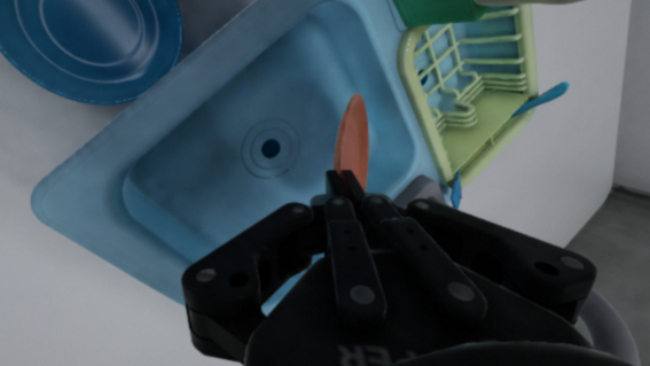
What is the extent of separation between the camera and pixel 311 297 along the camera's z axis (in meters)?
0.082

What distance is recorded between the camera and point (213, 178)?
0.777 ft

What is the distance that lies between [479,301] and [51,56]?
0.233 m

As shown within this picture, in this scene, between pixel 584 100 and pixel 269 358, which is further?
pixel 584 100

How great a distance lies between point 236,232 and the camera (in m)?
0.270

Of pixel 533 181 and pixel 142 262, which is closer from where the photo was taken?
pixel 142 262

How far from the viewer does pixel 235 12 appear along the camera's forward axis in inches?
9.02

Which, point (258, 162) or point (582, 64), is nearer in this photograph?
point (258, 162)

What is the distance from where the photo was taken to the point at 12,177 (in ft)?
0.621

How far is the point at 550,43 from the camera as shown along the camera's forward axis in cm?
49.5

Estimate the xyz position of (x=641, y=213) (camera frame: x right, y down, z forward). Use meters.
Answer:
(0.832, 0.075, 0.885)

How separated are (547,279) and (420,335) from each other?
4.5 cm

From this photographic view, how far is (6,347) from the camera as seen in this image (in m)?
0.230

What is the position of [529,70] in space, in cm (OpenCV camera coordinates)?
(19.5, -11.2, 30.0)

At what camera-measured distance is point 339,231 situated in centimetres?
10.0

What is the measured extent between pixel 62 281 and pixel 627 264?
1.145 meters

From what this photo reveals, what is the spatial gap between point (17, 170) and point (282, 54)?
0.719 feet
